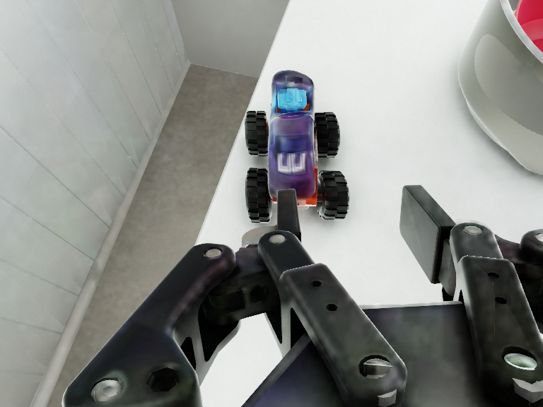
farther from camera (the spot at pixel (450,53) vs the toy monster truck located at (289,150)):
spot at pixel (450,53)
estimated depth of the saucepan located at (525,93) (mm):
212
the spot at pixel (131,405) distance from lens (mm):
74
